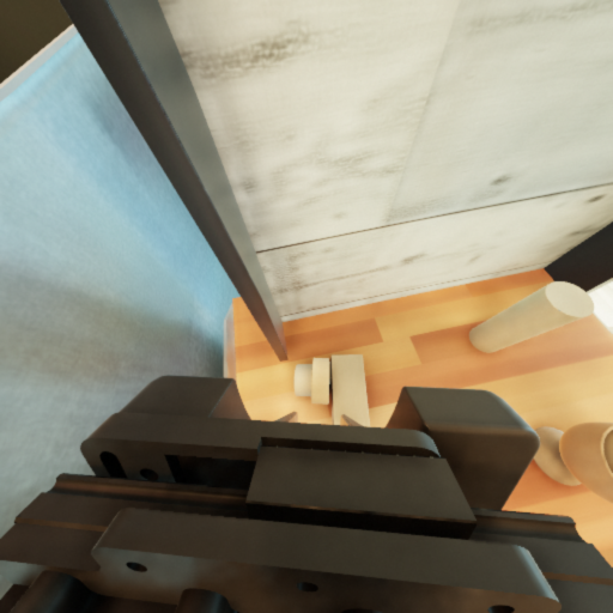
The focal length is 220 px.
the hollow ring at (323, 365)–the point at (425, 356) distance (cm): 11.5
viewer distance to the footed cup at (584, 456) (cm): 14.1
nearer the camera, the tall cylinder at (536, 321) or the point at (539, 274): tall cylinder at (536, 321)
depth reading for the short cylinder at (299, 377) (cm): 19.2
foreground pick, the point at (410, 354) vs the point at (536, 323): point at (536, 323)
